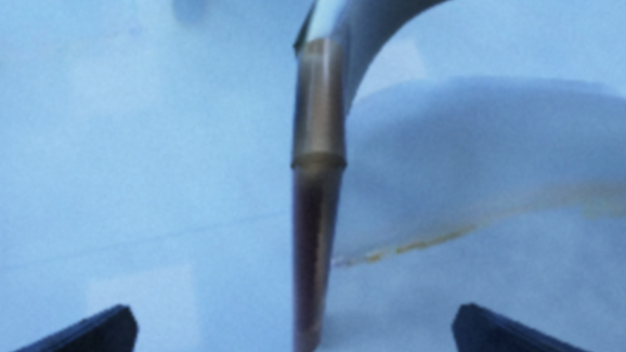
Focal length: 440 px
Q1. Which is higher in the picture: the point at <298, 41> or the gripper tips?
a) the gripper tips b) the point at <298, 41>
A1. b

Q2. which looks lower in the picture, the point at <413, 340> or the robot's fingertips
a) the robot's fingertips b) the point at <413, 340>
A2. b

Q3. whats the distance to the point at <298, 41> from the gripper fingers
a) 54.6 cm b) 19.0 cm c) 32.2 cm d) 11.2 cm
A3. b

